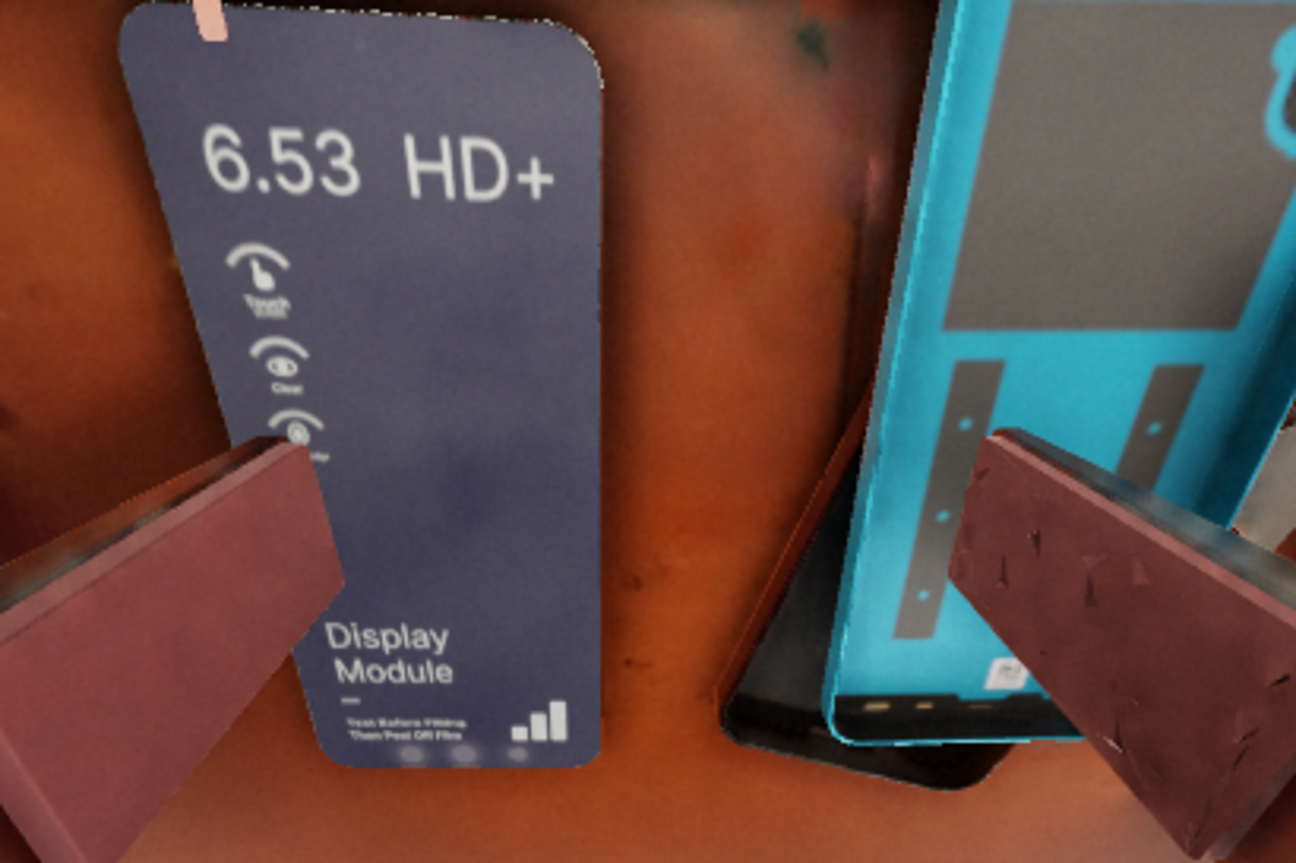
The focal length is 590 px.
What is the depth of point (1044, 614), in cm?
6.3
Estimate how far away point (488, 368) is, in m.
0.114
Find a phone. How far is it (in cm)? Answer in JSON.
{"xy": [295, 159], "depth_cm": 9.8}
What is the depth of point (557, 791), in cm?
17.9
